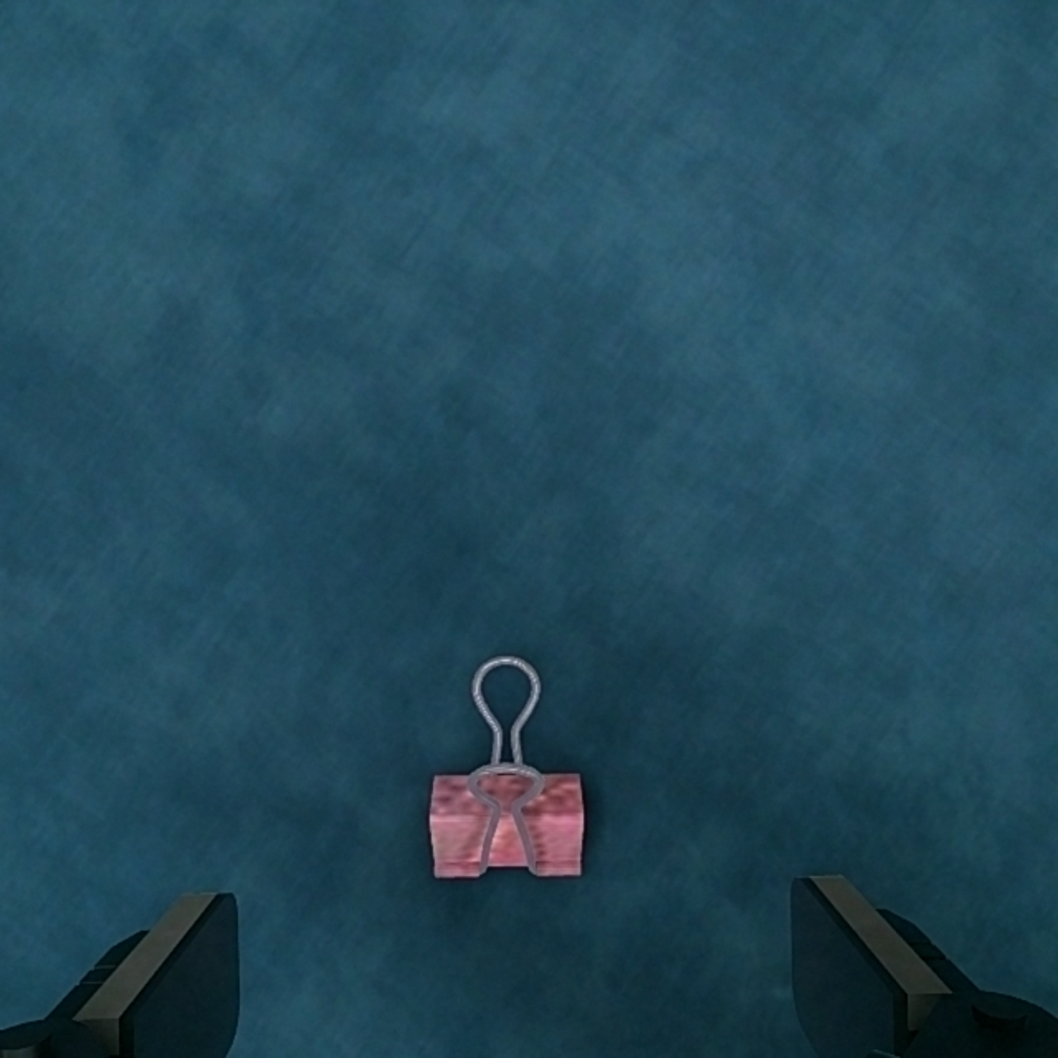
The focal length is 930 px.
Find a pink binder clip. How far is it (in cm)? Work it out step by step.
Position in the image: (488, 810)
Endpoints: (504, 656), (507, 866)
Span in pixels = √((507 − 504)² + (866 − 656)²) = 210 px
True span ≈ 4.5 cm
Depth = focal length × true span / span in pixels = 930 × 4.5 / 210 = 19.9 cm
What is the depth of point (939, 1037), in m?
0.09
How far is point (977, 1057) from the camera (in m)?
0.09
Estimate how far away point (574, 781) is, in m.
0.20
